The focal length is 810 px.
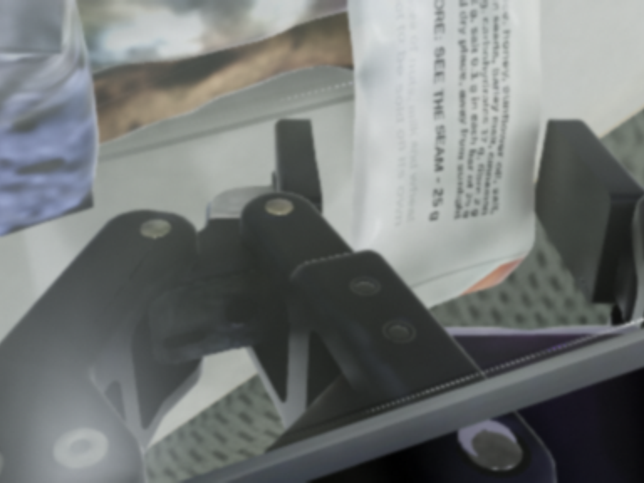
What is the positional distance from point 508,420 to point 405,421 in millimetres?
31

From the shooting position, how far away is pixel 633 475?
0.266ft

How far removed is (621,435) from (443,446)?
23 millimetres

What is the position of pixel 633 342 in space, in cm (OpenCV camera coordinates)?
(2.1, 0.7, 5.4)

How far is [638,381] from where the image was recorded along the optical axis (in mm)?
94

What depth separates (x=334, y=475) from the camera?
8.0cm

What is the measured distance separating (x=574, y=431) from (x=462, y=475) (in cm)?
1.9

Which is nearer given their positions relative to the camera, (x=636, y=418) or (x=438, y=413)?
(x=438, y=413)

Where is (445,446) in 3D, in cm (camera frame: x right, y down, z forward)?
(1.1, 1.9, 7.5)

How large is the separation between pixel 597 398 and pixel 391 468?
2.6 centimetres

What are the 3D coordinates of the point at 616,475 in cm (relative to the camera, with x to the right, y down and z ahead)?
(2.9, 2.3, 8.1)

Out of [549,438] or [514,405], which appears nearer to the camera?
[514,405]

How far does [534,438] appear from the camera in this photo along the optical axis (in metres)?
0.08

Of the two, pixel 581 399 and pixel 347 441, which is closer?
pixel 347 441

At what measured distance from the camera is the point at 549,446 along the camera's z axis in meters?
0.08

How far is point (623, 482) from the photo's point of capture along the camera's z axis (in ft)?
0.26

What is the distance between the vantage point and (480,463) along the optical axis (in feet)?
0.24

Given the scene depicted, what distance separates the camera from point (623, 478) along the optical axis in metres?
0.08

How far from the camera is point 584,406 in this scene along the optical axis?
0.09 m
